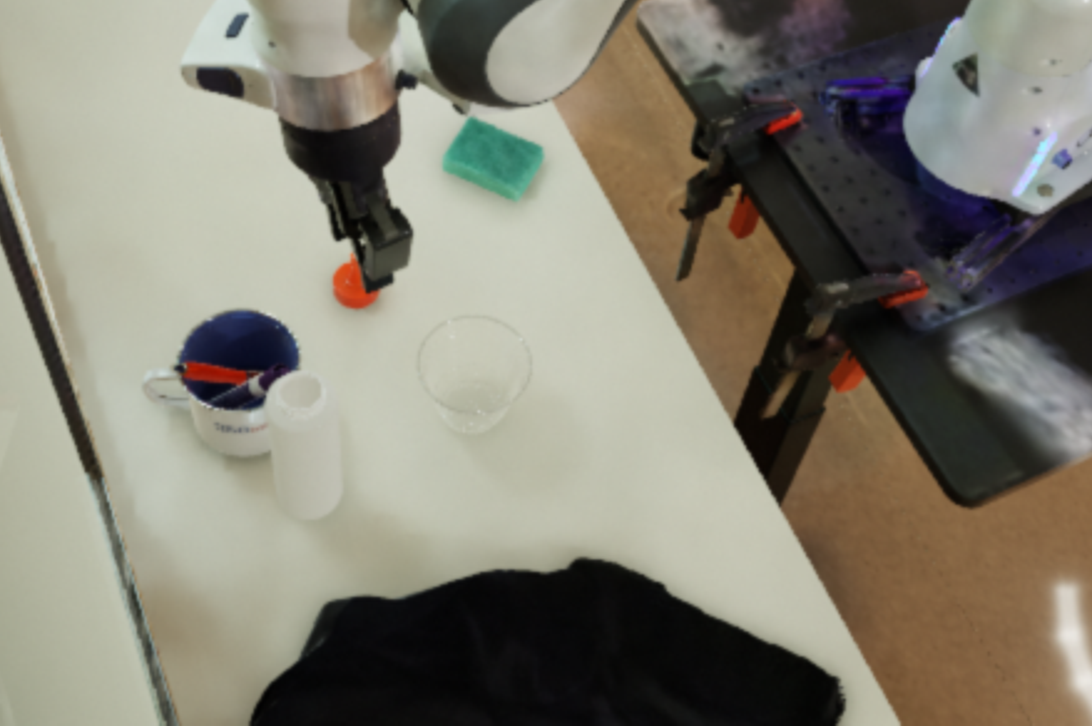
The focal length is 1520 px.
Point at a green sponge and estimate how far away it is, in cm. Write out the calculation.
Pixel: (471, 155)
Edges: (452, 141), (533, 176)
Size in the image = √((533 - 452)² + (176 - 141)²) = 88 px
Physical size ≈ 8.5 cm
Distance from the camera = focal length · physical size / size in the image = 1520 · 8.5 / 88 = 146.8 cm
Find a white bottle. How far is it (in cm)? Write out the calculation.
Pixel: (299, 413)
Edges: (271, 447), (340, 442)
Size in the image = √((340 - 271)² + (447 - 442)²) = 69 px
Physical size ≈ 5.2 cm
Distance from the camera = focal length · physical size / size in the image = 1520 · 5.2 / 69 = 114.6 cm
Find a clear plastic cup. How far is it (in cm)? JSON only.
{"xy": [463, 369], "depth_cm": 131.9}
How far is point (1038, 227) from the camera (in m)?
1.377
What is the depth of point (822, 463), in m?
2.202
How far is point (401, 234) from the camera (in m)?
0.960
